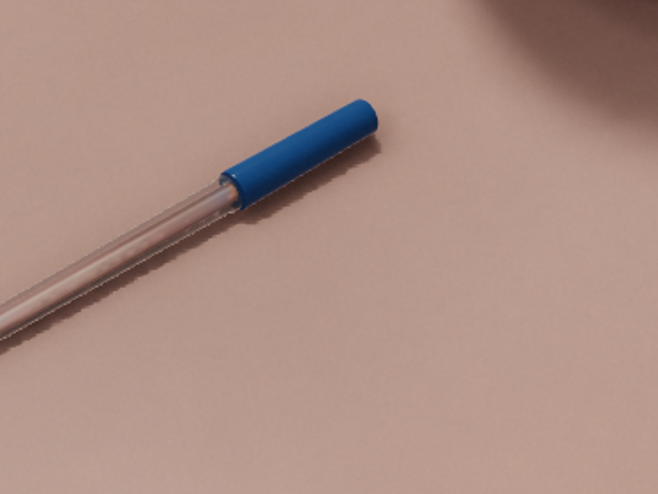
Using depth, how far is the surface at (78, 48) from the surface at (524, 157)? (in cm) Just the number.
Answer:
11.3
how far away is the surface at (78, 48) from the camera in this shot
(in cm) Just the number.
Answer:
100.3
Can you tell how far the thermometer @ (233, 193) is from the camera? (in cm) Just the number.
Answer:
95.2
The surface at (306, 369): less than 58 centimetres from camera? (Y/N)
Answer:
N
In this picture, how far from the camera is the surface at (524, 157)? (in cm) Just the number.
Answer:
97.2
